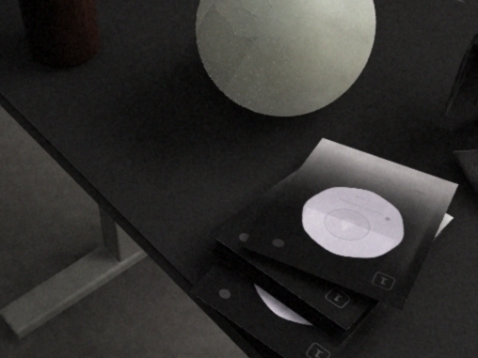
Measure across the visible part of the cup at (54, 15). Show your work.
Real size: about 7.7 cm
Edge pixels: (21, 19), (96, 11)
Size in the image = sqrt((96 - 21)^2 + (19 - 11)^2) = 75 px
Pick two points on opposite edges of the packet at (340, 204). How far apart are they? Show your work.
Real size: about 13.1 cm
Edge pixels: (287, 184), (432, 241)
Size in the image = sqrt((432 - 287)^2 + (241 - 184)^2) = 156 px
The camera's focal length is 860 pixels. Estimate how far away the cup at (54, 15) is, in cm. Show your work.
Distance from the camera = focal length * real size / size in the image = 860 * 7.7 / 75 = 88.3 cm
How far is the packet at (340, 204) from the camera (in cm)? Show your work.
Distance from the camera = focal length * real size / size in the image = 860 * 13.1 / 156 = 72.2 cm
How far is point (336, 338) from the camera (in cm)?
66.5
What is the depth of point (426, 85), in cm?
87.5
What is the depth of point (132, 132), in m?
0.841
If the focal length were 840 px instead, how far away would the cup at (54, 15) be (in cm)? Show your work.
Distance from the camera = focal length * real size / size in the image = 840 * 7.7 / 75 = 86.2 cm
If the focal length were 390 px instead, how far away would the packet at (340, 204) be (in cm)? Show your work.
Distance from the camera = focal length * real size / size in the image = 390 * 13.1 / 156 = 32.8 cm
